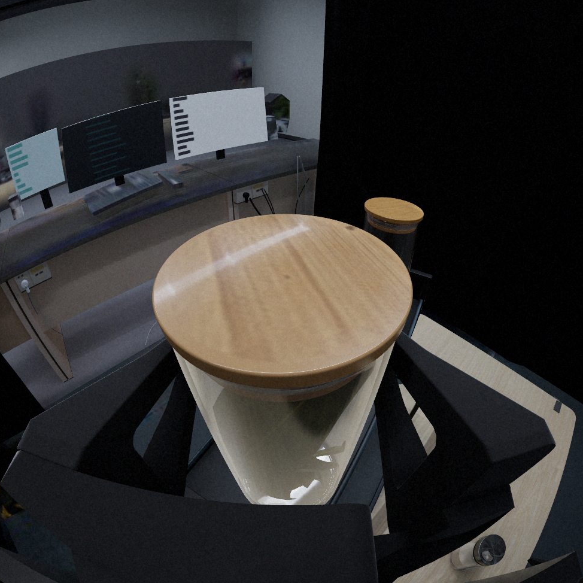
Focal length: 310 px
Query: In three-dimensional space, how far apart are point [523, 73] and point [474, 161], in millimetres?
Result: 470
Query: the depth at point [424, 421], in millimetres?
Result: 603
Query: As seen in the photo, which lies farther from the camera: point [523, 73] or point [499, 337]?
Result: point [499, 337]
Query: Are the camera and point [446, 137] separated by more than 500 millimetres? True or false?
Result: True
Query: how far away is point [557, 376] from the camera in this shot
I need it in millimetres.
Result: 1276
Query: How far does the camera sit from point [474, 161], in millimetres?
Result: 1113
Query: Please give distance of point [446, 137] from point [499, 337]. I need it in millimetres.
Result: 1092
